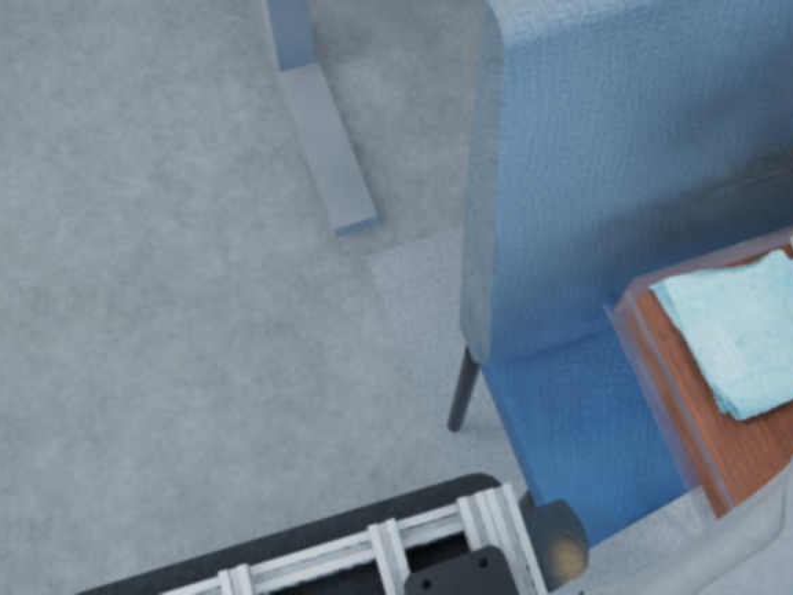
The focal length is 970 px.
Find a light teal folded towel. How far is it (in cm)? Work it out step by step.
Position in the image: (737, 336)
Edges: (720, 268), (791, 400)
Size in pixels = √((791 - 720)² + (400 - 268)²) = 150 px
True size ≈ 10.9 cm
Distance from the camera = focal length × true size / size in pixels = 970 × 10.9 / 150 = 70.5 cm
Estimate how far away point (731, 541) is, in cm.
40.3
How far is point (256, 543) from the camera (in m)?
0.70
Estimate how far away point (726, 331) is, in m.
0.72
